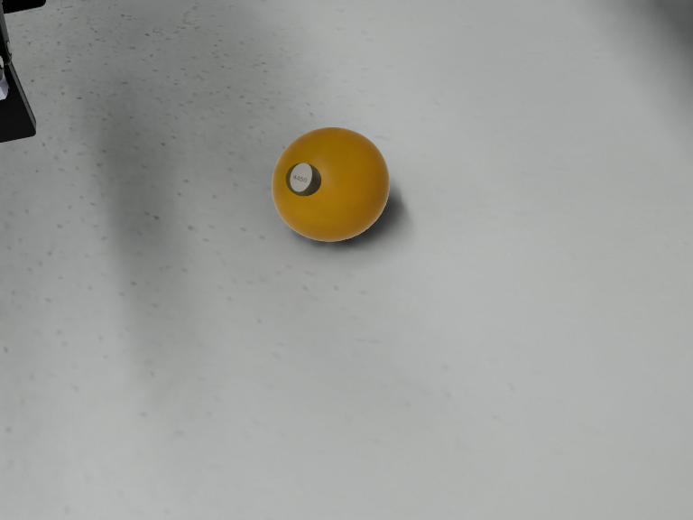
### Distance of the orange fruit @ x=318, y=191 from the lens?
Around 28.2 inches

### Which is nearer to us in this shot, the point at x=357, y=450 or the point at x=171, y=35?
The point at x=357, y=450

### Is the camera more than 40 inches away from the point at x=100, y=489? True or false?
False

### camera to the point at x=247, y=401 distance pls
Around 26.4 inches

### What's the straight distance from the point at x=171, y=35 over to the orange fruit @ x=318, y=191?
Around 9.0 inches

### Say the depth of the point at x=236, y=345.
Around 27.5 inches

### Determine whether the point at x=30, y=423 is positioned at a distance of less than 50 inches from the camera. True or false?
True

